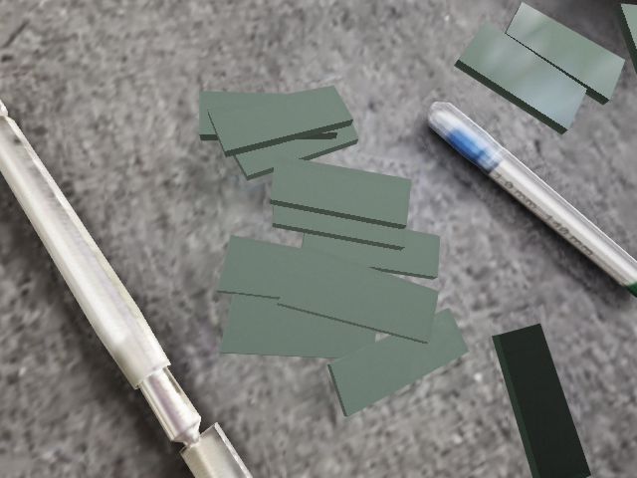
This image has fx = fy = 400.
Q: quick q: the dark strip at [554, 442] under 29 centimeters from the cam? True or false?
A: True.
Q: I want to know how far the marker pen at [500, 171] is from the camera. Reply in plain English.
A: I'd estimate 20.0 centimeters.
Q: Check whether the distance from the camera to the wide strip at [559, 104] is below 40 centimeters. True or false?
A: True.
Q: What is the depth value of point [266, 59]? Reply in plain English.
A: The camera is 21.4 centimeters from point [266, 59].
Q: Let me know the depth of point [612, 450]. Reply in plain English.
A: 17.5 centimeters, roughly.
